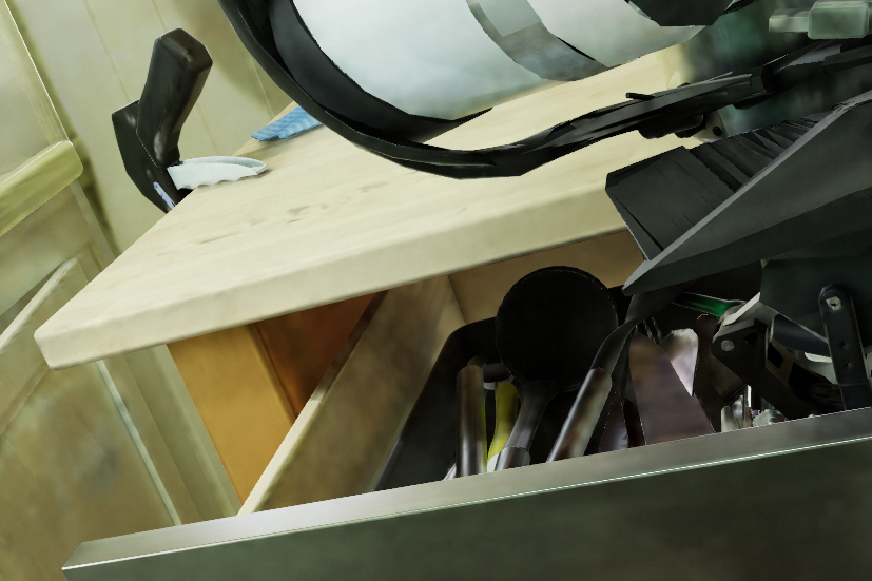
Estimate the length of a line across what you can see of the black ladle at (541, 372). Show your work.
Actual size: about 6.1 cm
Endpoints: (494, 341), (571, 391)
Size in pixels = sqrt((571 - 494)^2 + (391 - 341)^2) = 92 px
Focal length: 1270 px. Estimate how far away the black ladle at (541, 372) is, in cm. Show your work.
Depth = focal length * actual size / size in pixels = 1270 * 6.1 / 92 = 84.2 cm
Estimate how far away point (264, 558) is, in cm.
50.7
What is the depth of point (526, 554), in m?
0.47
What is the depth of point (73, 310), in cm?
78.3
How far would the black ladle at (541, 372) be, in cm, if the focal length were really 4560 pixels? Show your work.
Depth = focal length * actual size / size in pixels = 4560 * 6.1 / 92 = 302.3 cm
